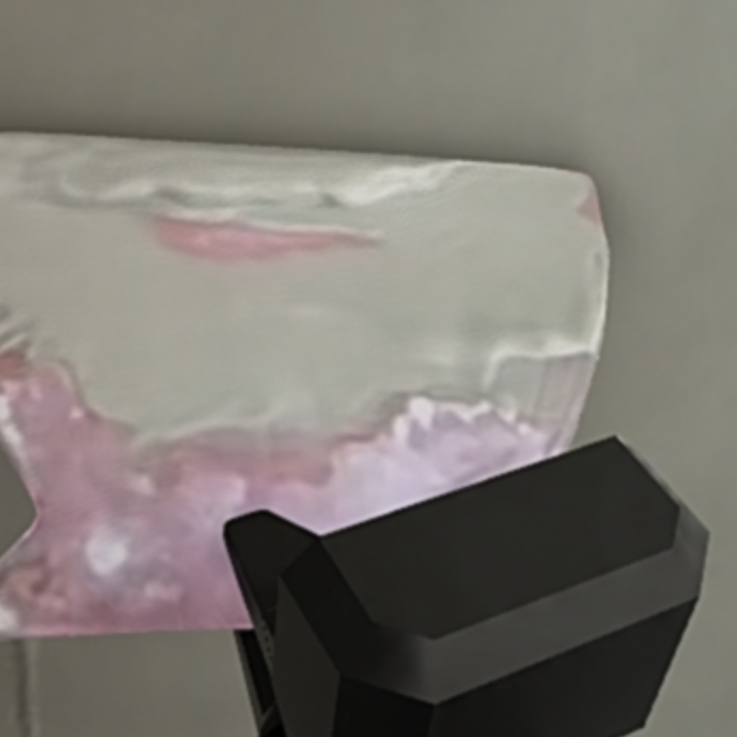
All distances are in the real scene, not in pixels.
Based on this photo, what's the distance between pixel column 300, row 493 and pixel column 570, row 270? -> 9.7 centimeters
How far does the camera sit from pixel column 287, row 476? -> 30.9 centimeters
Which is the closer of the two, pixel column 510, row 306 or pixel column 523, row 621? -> pixel column 523, row 621
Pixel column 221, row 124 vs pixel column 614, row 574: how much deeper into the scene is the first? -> 16.7 centimeters
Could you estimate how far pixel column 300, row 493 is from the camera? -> 30.7 centimeters
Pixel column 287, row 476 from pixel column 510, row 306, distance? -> 7.5 centimeters
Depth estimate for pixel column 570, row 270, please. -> 35.3 centimeters
